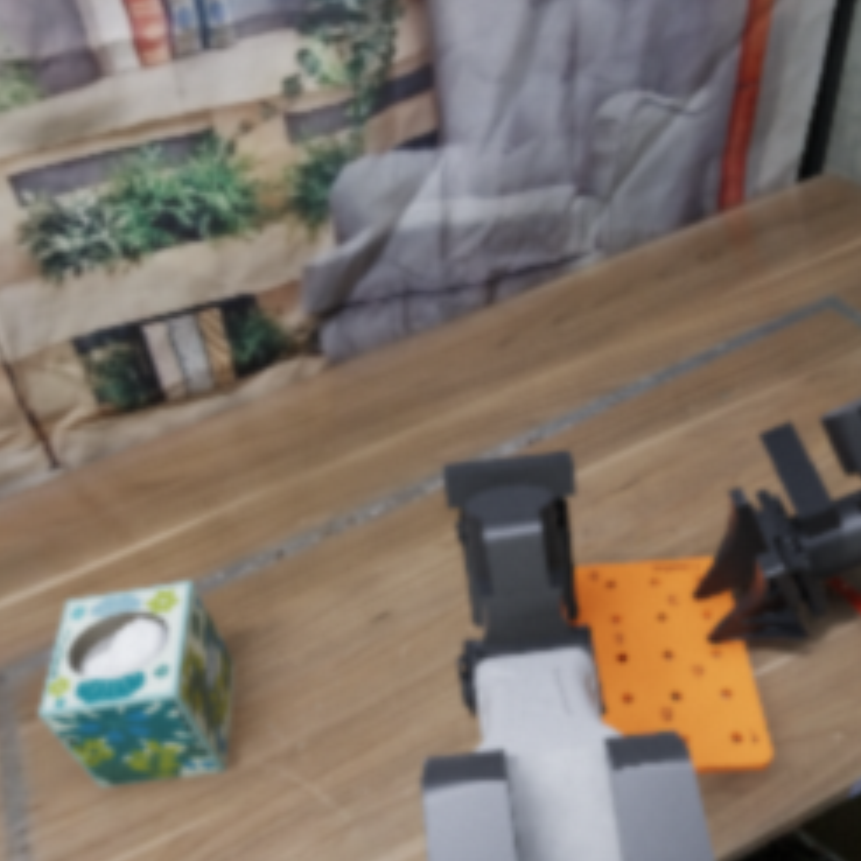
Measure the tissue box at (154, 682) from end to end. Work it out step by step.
Physical span ≈ 17.1 cm
Endpoints: (42, 697), (234, 673)
Span in pixels = sqrt((234 - 42)^2 + (697 - 673)^2) = 193 px
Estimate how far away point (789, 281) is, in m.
1.128
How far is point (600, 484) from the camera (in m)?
0.932
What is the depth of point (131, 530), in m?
1.000
